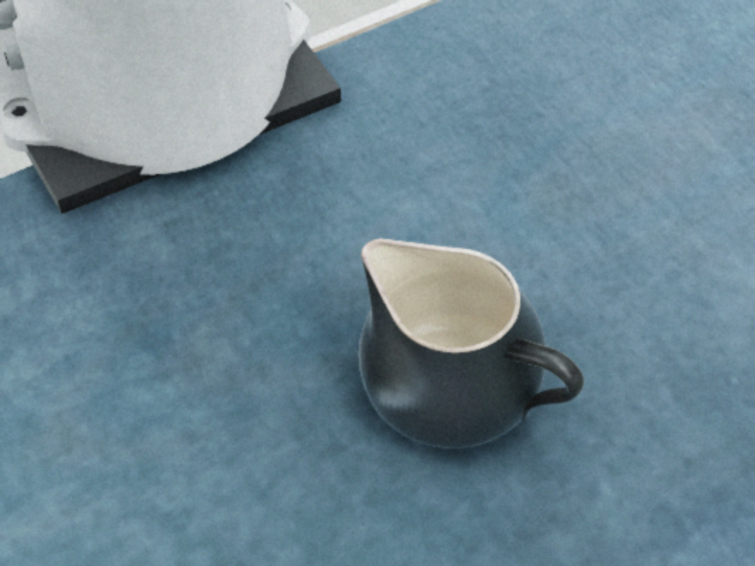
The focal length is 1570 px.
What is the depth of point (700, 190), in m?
0.864
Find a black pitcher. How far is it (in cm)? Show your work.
Location: (467, 321)
Edge pixels: (470, 446), (473, 250)
Span in the image = sqrt((473 - 470)^2 + (446 - 250)^2) = 196 px
Actual span: about 9.3 cm
Depth = focal length * actual span / span in the image = 1570 * 9.3 / 196 = 74.5 cm
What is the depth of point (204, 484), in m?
0.751
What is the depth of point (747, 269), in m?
0.832
